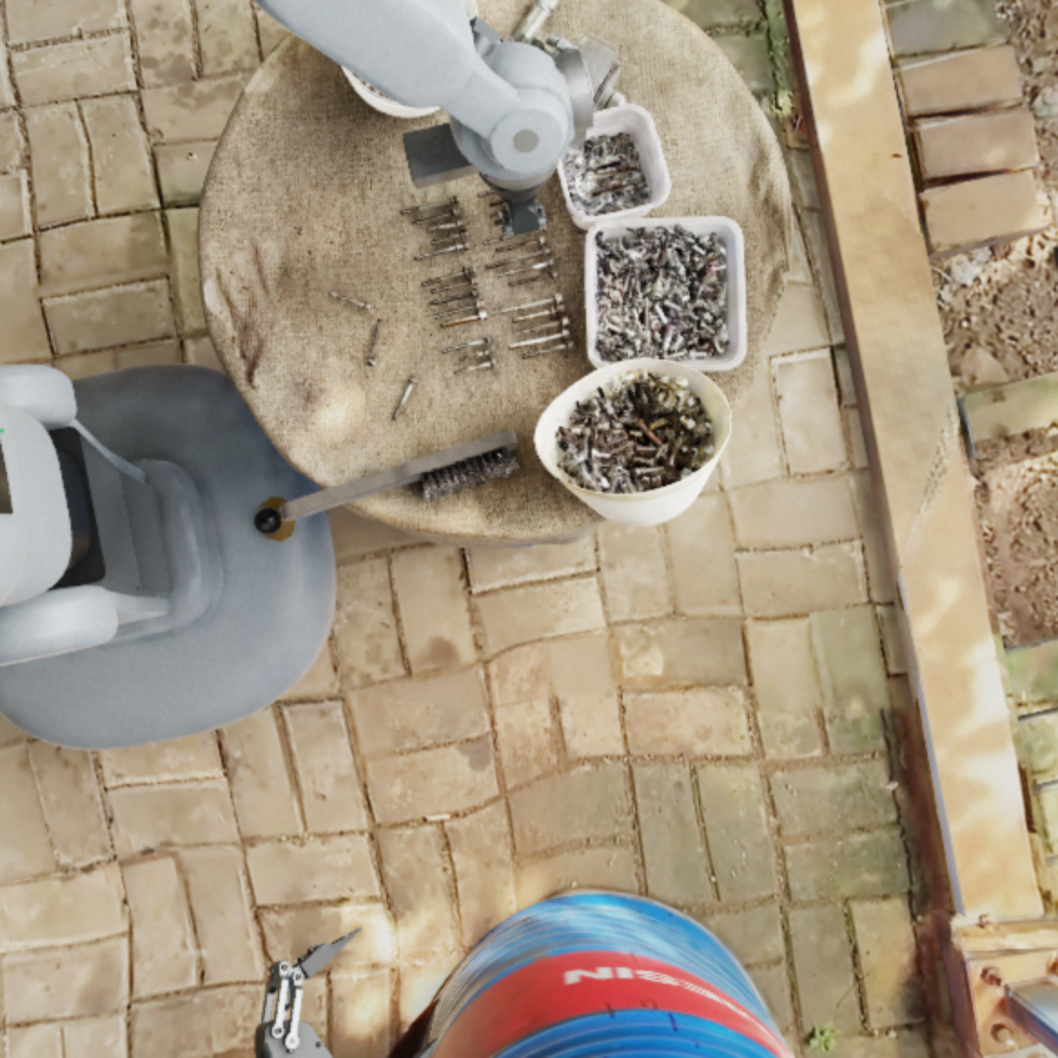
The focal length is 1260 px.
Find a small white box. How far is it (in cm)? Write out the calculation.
Location: (645, 135)
Edge pixels: (559, 179), (662, 153)
Size in pixels = √((662 - 559)² + (179 - 153)²) = 106 px
Actual size ≈ 10.0 cm
Distance from the camera = focal length · actual size / size in pixels = 1260 · 10.0 / 106 = 118.9 cm
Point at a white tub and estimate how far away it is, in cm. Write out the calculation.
Location: (661, 499)
Edge pixels: (583, 500), (689, 368)
Size in pixels = √((689 - 583)² + (500 - 368)²) = 169 px
Actual size ≈ 15.9 cm
Distance from the camera = focal length · actual size / size in pixels = 1260 · 15.9 / 169 = 118.5 cm
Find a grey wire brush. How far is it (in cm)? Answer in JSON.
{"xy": [463, 458], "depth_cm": 119.2}
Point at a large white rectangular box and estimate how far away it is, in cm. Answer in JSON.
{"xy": [735, 244], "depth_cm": 119.1}
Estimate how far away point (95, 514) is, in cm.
122.5
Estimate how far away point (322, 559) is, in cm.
188.5
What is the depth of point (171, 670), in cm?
182.3
